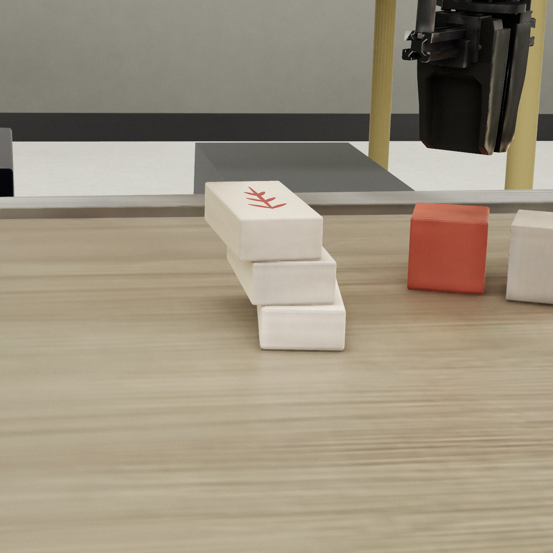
> what depth is the white block located at x=285, y=228 at
[centimetres]
Approx. 46.9 cm.
> what depth is the red cube located at x=440, y=255 at
[centimetres]
Approx. 54.7 cm.
> what depth is the surface at x=254, y=532 at
[centimetres]
Approx. 34.0 cm.
> what depth is the surface at x=383, y=316 at
[centimetres]
Approx. 51.7 cm.
> what depth is the surface at x=109, y=383 at
[centimetres]
Approx. 43.9 cm.
> what depth is the surface at x=150, y=205 at
[centimetres]
Approx. 66.1 cm.
> need distance the red cube located at x=440, y=255 to the white block located at x=285, y=228
[centimetres]
Approx. 9.7 cm.
